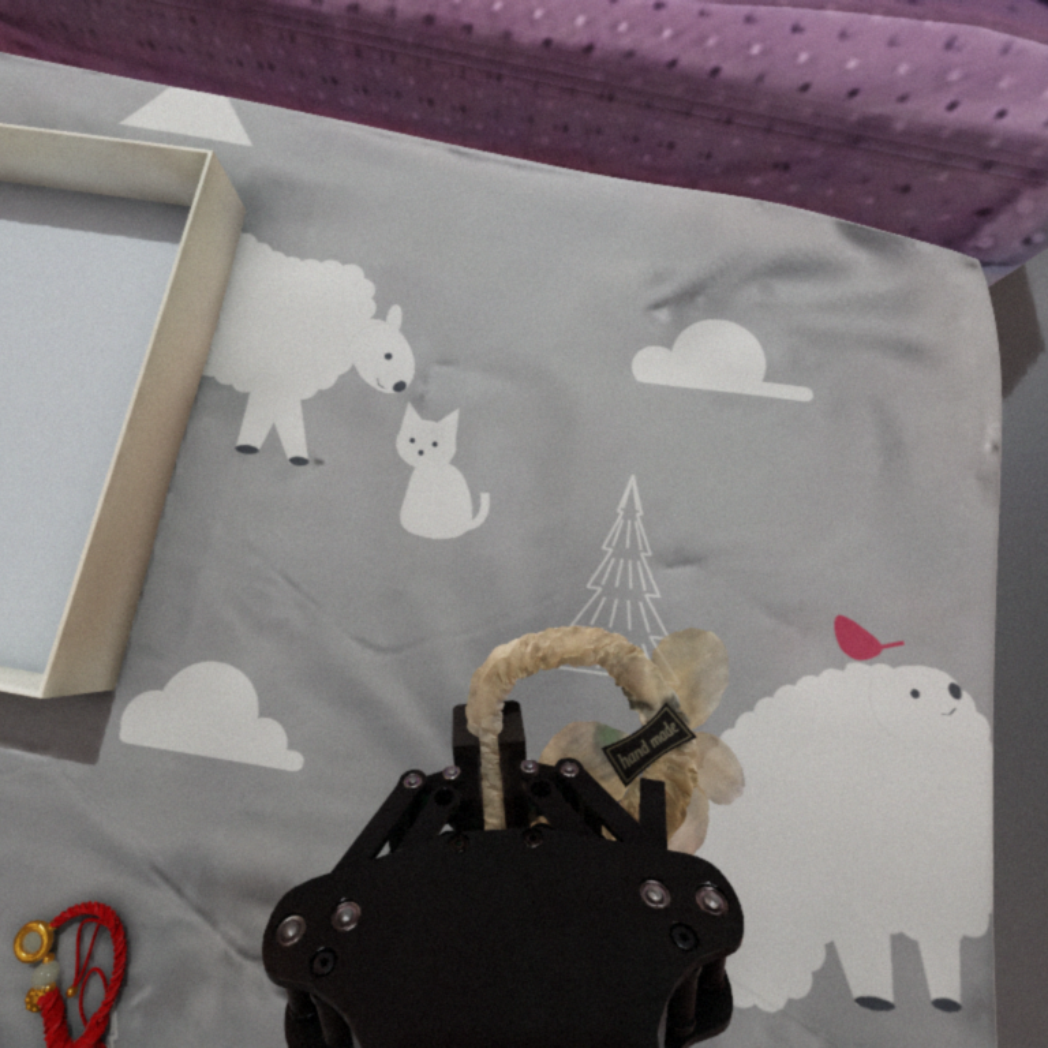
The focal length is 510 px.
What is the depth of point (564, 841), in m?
0.111
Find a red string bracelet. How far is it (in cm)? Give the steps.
Position in the image: (55, 1026)
Edge pixels: (30, 989), (125, 968)
Size in pixels = sqrt((125 - 30)^2 + (989 - 968)^2) = 97 px
Real size ≈ 3.7 cm
Distance from the camera = focal length * real size / size in pixels = 510 * 3.7 / 97 = 19.5 cm
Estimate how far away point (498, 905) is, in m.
0.099
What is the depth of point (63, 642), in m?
0.190
